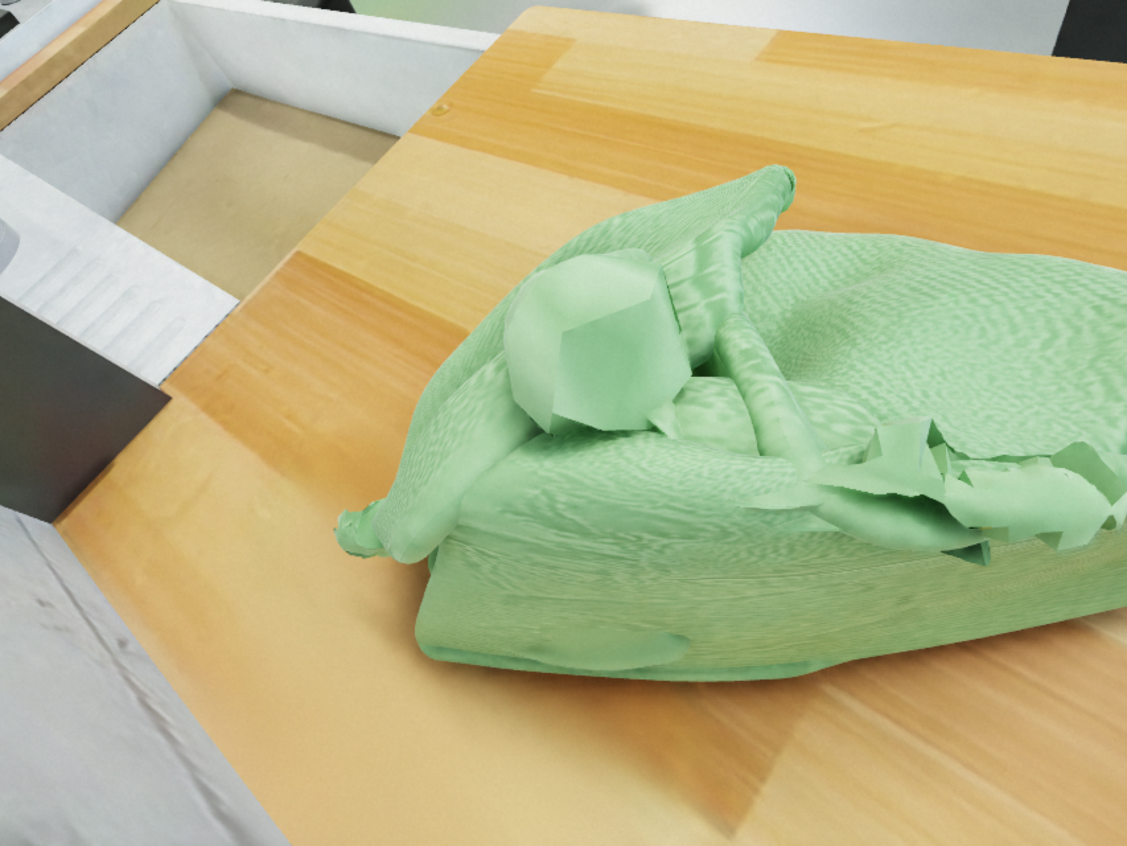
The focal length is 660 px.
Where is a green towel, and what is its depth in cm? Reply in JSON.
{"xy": [628, 391], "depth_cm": 6.5}
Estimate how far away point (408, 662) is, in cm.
13.7
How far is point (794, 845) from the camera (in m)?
0.103
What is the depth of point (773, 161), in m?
0.178
